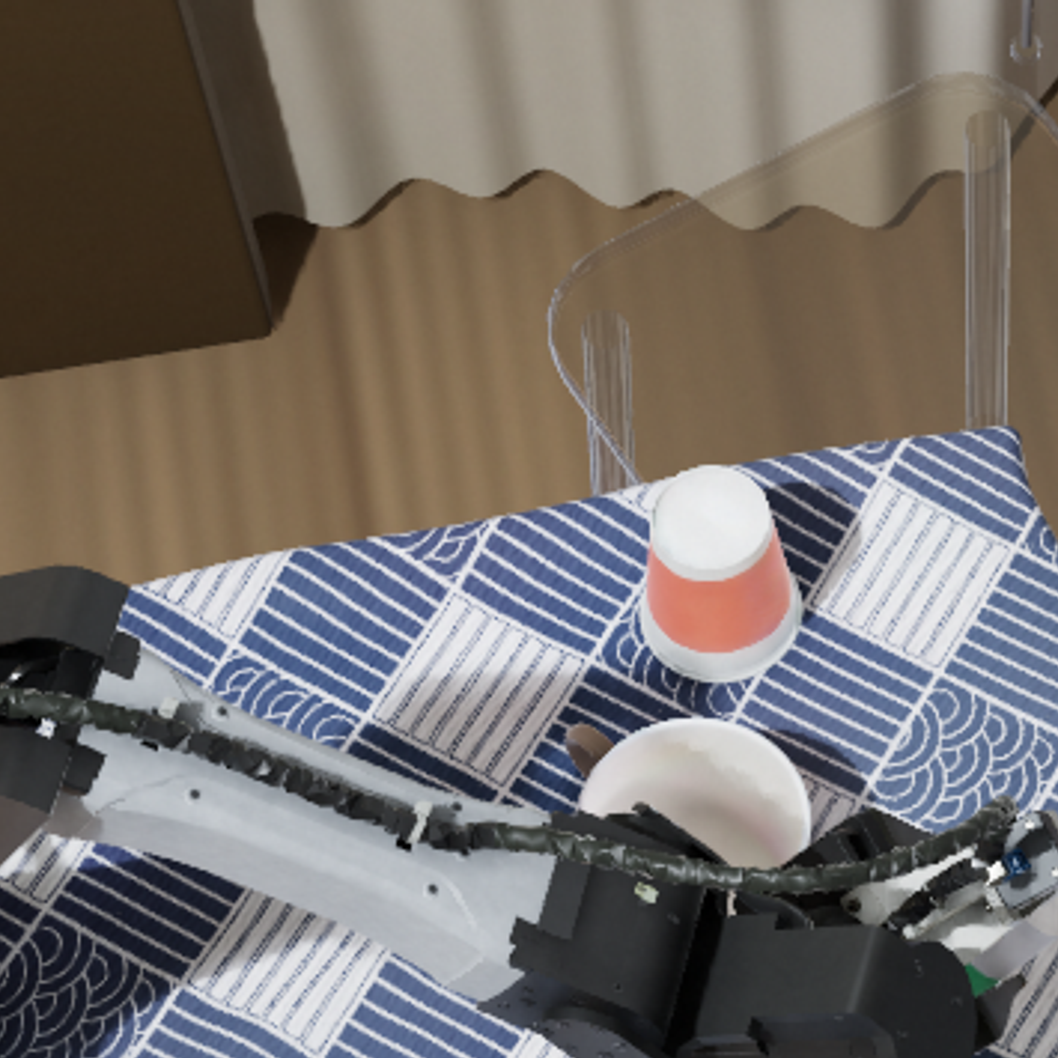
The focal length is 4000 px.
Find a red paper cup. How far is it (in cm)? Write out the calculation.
Position in the image: (689, 618)
Opposite edges: (647, 573), (792, 573)
Apparent size = 792 - 647 = 145 px
Actual size: about 6.9 cm
Depth = focal length * actual size / apparent size = 4000 * 6.9 / 145 = 190.3 cm
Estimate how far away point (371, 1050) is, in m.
1.80
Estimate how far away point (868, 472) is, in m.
1.93
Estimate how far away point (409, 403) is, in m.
2.81
